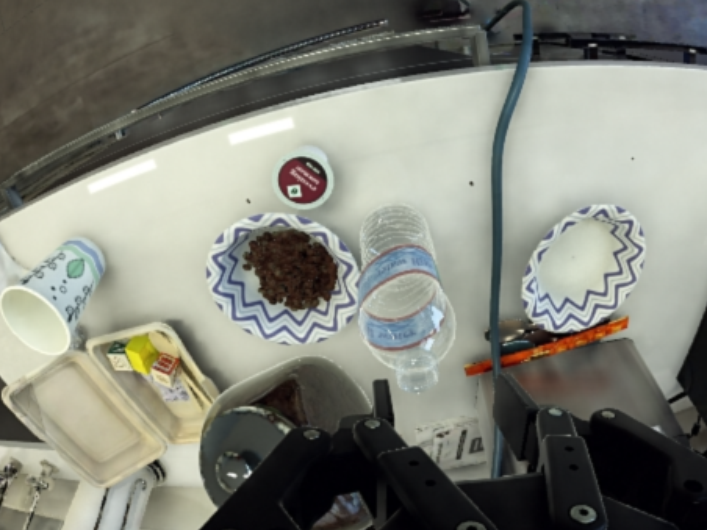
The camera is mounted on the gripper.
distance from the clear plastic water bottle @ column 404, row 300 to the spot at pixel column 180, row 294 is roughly 11.5 inches
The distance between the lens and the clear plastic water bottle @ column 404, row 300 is 9.7 inches.
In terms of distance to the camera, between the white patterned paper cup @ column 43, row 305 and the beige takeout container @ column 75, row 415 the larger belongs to the beige takeout container.
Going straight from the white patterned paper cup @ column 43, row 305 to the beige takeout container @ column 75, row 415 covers 8.0 inches.
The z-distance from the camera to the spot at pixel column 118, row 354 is 17.3 inches.
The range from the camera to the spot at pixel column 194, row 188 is 14.5 inches.
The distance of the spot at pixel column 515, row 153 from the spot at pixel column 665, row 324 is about 14.0 inches.
